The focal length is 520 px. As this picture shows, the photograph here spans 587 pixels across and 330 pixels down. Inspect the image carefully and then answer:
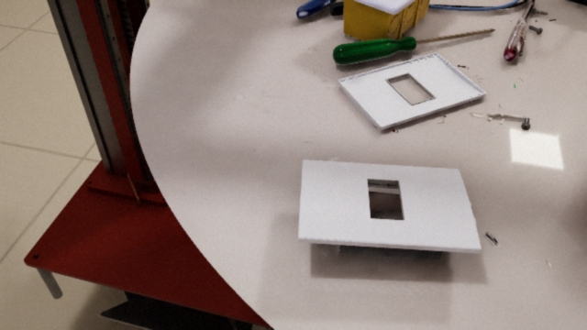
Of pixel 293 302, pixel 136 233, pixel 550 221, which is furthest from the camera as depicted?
pixel 136 233

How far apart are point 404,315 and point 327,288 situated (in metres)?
0.053

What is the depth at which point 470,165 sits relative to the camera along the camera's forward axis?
43.8 cm

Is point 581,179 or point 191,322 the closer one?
point 581,179

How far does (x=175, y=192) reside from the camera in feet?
1.355

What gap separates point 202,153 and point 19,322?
38.56 inches

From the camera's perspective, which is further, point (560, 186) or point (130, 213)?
point (130, 213)

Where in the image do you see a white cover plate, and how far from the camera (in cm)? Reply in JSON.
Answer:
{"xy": [325, 183], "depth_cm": 37.6}

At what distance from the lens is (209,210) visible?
40.0 cm

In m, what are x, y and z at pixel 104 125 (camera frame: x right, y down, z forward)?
(-0.372, -0.078, 1.022)

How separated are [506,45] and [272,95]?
0.260 metres

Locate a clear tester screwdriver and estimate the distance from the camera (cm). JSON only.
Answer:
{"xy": [519, 41], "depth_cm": 55.5}

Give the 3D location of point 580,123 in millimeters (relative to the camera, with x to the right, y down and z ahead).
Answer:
(264, -38, 479)

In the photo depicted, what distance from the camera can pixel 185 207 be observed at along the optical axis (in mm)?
402

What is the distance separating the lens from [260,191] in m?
0.415

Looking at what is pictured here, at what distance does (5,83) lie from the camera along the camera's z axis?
183.2 centimetres

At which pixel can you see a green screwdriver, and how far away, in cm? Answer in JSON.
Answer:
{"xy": [393, 46], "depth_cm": 54.3}

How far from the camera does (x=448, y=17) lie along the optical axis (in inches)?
24.38

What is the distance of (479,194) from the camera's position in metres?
0.414

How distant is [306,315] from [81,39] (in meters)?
0.733
